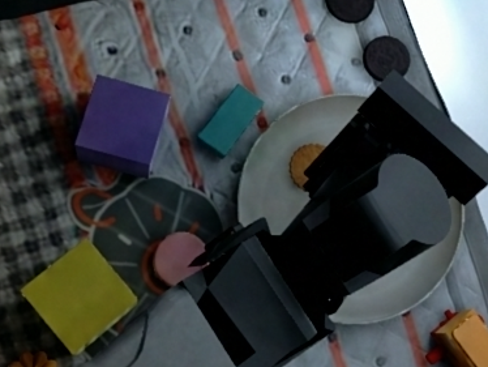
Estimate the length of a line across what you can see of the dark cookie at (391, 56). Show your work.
Actual size ≈ 4.5 cm
Opposite edges: (363, 63), (409, 52)
Apparent size = √((409 - 363)² + (63 - 52)²) = 47 px
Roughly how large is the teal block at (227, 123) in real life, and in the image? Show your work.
Actual size ≈ 6.1 cm
Opposite edges: (208, 150), (251, 92)
Apparent size = √((251 - 208)² + (150 - 92)²) = 72 px
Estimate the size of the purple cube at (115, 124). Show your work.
Actual size ≈ 6.1 cm
Opposite edges: (83, 115), (160, 137)
Apparent size = √((160 - 83)² + (137 - 115)²) = 80 px
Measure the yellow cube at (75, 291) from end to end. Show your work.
Actual size ≈ 6.3 cm
Opposite edges: (52, 263), (106, 329)
Apparent size = √((106 - 52)² + (329 - 263)²) = 85 px
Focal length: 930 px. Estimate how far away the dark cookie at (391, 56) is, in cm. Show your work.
Depth = focal length × actual size / apparent size = 930 × 4.5 / 47 = 89.0 cm
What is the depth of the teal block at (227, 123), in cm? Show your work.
Depth = focal length × actual size / apparent size = 930 × 6.1 / 72 = 78.8 cm
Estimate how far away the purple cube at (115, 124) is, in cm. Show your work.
Depth = focal length × actual size / apparent size = 930 × 6.1 / 80 = 70.9 cm
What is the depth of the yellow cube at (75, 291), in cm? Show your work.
Depth = focal length × actual size / apparent size = 930 × 6.3 / 85 = 68.9 cm
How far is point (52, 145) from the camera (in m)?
0.767
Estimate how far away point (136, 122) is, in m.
0.724
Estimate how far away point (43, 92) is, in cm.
77.6
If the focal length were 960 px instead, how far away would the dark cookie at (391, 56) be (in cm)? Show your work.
Depth = focal length × actual size / apparent size = 960 × 4.5 / 47 = 91.9 cm
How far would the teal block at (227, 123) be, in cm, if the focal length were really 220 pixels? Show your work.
Depth = focal length × actual size / apparent size = 220 × 6.1 / 72 = 18.6 cm
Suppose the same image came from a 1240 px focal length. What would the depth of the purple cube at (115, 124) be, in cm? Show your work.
Depth = focal length × actual size / apparent size = 1240 × 6.1 / 80 = 94.5 cm
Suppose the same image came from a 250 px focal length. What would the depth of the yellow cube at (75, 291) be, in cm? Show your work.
Depth = focal length × actual size / apparent size = 250 × 6.3 / 85 = 18.5 cm
